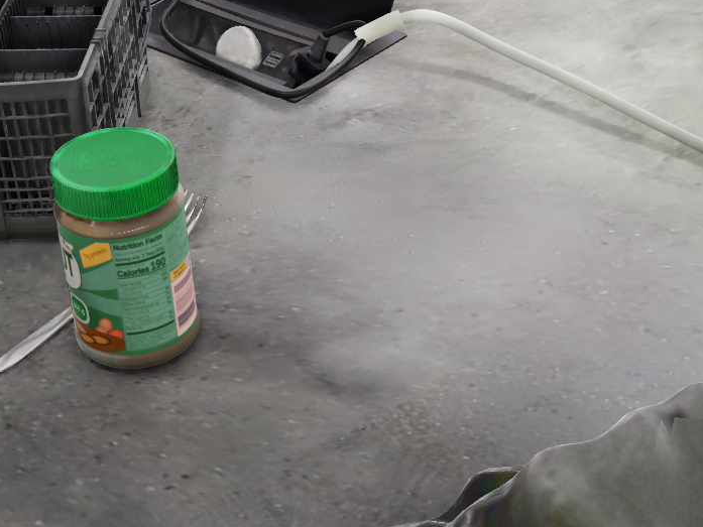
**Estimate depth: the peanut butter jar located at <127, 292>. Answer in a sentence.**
Looking through the camera, the peanut butter jar located at <127, 292> is about 93.6 cm away.

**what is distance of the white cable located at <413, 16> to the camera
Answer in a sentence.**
From the viewpoint of this photo, the white cable located at <413, 16> is 127.8 cm away.

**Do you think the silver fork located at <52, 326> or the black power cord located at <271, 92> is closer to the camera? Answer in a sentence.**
Of the two, the silver fork located at <52, 326> and the black power cord located at <271, 92>, the one nearest the camera is the silver fork.

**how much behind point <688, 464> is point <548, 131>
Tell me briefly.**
The range offset of point <548, 131> beyond point <688, 464> is 42.0 cm.

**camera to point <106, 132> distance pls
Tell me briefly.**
The camera is separated from point <106, 132> by 95.3 cm.

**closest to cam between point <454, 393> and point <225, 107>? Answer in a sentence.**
Of point <454, 393> and point <225, 107>, the lower depth value goes to point <454, 393>.

